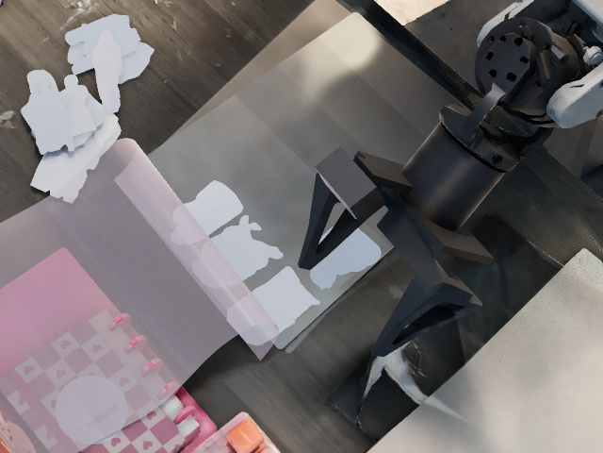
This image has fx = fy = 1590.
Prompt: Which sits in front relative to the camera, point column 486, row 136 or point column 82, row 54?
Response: Point column 486, row 136

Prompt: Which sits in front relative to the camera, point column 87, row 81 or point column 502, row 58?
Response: Point column 502, row 58

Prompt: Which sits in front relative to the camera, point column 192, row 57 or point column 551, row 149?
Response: Point column 192, row 57

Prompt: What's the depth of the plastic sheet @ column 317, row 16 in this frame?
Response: ~1.51 m

